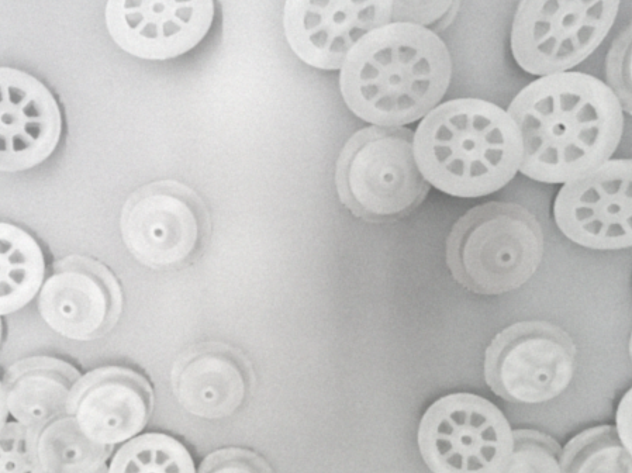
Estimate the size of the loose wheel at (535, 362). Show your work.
True span: about 2.8 cm
Edge pixels: (482, 362), (577, 362)
Apparent span = 577 - 482 = 95 px
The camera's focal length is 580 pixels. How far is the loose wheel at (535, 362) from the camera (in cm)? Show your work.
Depth = focal length * true span / apparent span = 580 * 2.8 / 95 = 17.1 cm
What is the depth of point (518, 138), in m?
0.15
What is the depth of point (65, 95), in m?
0.17
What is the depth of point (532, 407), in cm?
18.8
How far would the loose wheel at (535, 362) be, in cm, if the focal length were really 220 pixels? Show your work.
Depth = focal length * true span / apparent span = 220 * 2.8 / 95 = 6.5 cm
